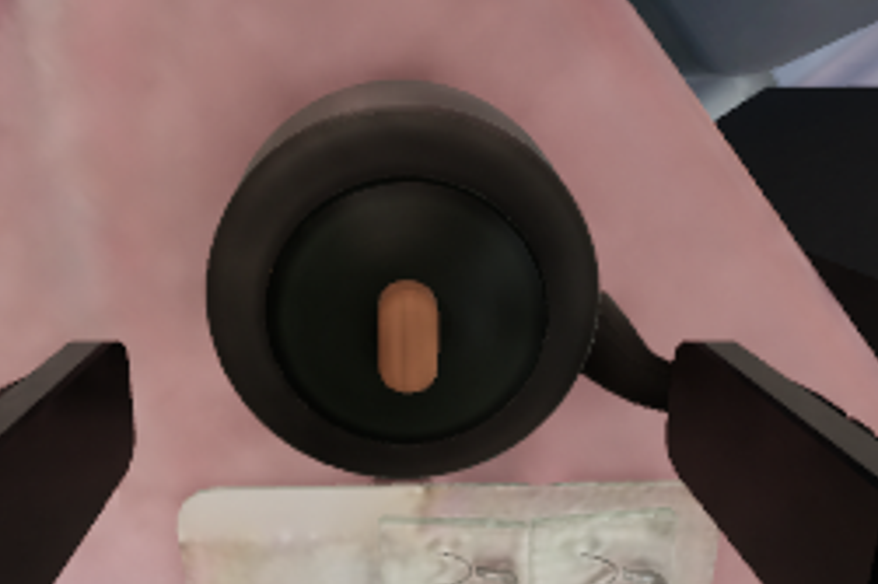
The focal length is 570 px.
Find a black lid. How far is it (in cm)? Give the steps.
Location: (355, 281)
Edge pixels: (265, 309), (549, 309)
Size in pixels = 549 - 265 = 284 px
True size ≈ 5.9 cm
Depth = focal length × true size / size in pixels = 570 × 5.9 / 284 = 11.8 cm
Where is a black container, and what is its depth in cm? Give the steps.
Location: (606, 344)
Edge pixels: (363, 84), (474, 464)
Size in pixels = √((474 - 363)² + (464 - 84)²) = 396 px
True size ≈ 9.1 cm
Depth = focal length × true size / size in pixels = 570 × 9.1 / 396 = 13.1 cm
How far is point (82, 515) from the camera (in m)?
0.08
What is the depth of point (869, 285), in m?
0.25
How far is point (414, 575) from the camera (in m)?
0.19
